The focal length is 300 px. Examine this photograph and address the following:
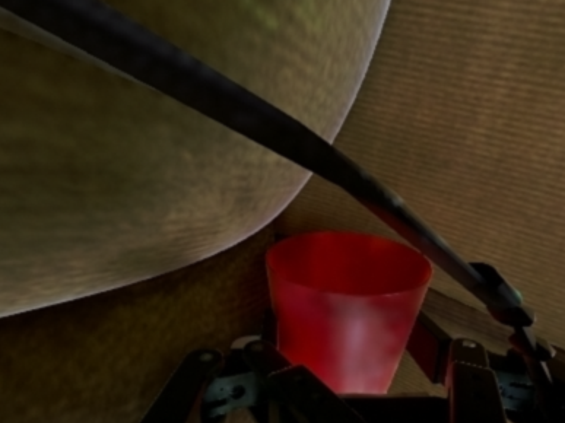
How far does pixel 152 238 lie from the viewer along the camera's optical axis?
0.079 meters

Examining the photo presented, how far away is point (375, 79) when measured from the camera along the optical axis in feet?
0.537

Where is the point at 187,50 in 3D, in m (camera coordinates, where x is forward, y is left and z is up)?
(0.056, 0.016, 0.026)

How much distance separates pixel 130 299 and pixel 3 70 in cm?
9.6

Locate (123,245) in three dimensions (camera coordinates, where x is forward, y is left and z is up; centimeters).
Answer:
(7.4, 3.9, -1.0)

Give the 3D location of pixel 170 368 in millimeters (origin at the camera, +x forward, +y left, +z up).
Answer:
(111, 45, -64)

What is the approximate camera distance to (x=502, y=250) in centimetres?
15.6

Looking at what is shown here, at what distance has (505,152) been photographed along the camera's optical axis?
14.8 centimetres

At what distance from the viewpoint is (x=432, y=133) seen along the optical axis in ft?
0.525

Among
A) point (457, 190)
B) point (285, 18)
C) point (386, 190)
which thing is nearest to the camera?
point (386, 190)

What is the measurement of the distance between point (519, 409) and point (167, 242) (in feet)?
0.445

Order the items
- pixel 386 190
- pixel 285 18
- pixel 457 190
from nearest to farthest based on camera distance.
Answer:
1. pixel 386 190
2. pixel 285 18
3. pixel 457 190

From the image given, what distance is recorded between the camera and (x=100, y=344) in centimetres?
10.2

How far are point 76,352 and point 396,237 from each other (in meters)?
0.170

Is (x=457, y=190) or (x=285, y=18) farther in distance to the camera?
(x=457, y=190)

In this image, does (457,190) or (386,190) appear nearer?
(386,190)

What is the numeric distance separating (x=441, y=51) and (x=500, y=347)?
0.164 m

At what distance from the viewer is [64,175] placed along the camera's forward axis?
0.173 ft

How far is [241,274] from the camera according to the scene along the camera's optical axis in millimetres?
155

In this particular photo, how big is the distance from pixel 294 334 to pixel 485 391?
0.072 meters

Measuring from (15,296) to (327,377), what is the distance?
0.113 m

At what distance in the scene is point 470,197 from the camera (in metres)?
0.159
